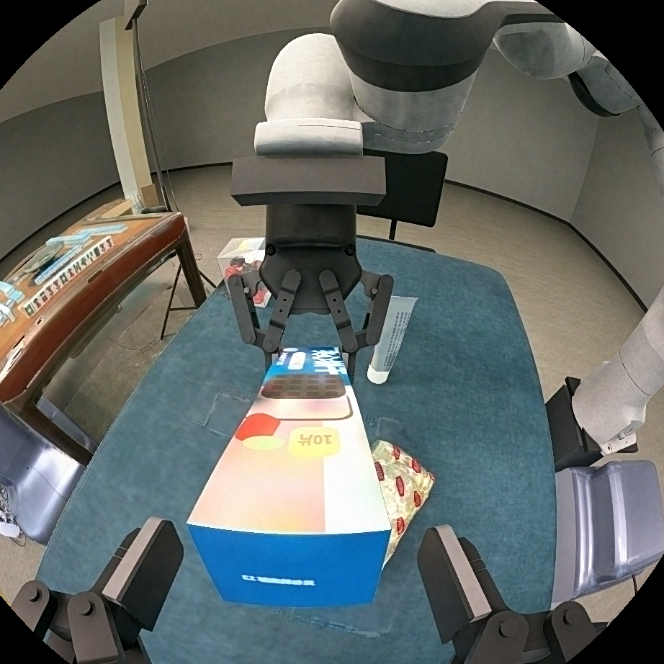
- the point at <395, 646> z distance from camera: 15.9 centimetres.
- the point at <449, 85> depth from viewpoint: 11.4 centimetres.
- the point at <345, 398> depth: 14.3 centimetres.
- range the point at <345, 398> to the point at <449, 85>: 20.1 centimetres.
